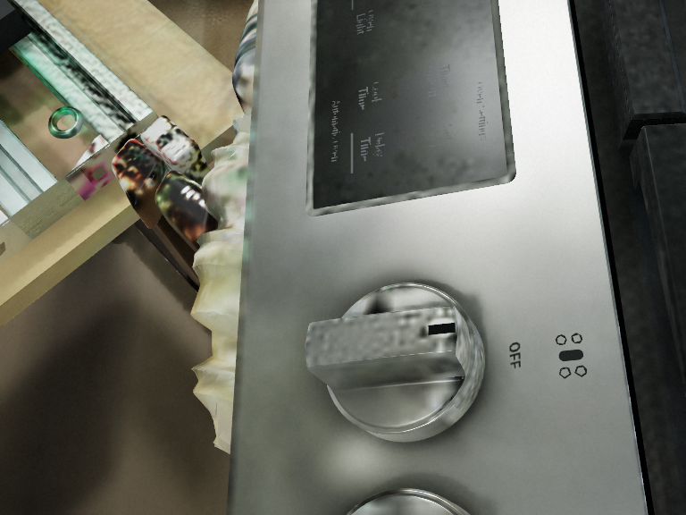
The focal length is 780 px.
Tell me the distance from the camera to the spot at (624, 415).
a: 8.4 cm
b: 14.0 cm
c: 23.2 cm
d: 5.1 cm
c
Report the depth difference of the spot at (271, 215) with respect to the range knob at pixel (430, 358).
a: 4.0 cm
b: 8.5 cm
b
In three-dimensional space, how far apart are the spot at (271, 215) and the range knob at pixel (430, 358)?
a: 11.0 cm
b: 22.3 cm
a
